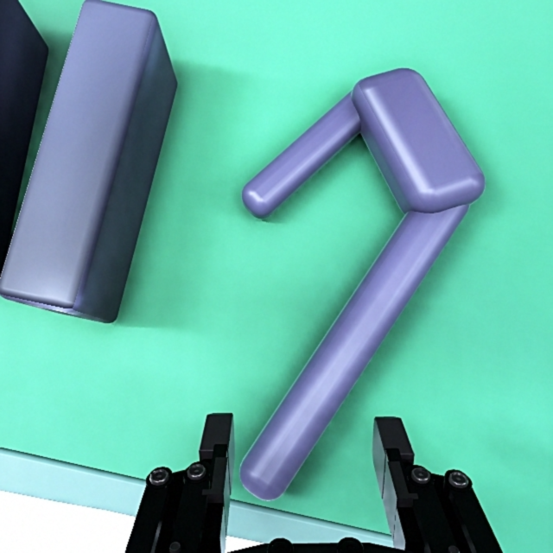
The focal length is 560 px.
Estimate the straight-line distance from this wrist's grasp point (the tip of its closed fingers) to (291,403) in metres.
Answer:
0.074

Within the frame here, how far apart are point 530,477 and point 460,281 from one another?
0.103 metres

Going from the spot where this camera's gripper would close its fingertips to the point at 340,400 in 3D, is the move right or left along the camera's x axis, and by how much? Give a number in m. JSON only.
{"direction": "right", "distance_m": 0.021}

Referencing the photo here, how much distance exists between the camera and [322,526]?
267 mm

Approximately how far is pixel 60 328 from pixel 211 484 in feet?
0.533

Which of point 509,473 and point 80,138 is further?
point 509,473

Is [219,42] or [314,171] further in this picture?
[219,42]

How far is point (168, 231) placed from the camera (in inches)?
11.37

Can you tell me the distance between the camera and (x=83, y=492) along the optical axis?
266mm

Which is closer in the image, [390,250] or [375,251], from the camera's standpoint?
[390,250]

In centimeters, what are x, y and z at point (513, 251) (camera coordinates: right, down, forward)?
(12.5, -1.3, 29.3)

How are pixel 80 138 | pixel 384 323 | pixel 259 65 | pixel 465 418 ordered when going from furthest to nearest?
1. pixel 259 65
2. pixel 465 418
3. pixel 384 323
4. pixel 80 138

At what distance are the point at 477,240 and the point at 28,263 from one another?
0.714 feet

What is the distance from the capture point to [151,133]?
0.886 feet

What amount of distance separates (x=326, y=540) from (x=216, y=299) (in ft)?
0.422

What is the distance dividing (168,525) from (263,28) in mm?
258

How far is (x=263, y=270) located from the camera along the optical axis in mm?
287

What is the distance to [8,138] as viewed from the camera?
267mm

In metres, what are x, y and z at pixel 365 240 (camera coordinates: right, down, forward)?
(0.047, -0.019, 0.291)

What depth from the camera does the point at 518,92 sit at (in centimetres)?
30.6

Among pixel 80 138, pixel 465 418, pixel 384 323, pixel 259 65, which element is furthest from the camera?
pixel 259 65

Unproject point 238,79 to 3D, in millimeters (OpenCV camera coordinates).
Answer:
(-20, -107, 302)

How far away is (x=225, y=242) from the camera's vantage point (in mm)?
289

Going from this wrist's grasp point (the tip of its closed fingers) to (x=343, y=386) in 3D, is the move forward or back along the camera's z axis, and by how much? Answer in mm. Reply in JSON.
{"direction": "forward", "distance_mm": 75}

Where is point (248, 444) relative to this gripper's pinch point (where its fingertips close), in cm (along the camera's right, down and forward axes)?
(-2.3, 3.2, 9.5)

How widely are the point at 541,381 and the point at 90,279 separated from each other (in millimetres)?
225

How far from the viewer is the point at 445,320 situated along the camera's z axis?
0.286 m
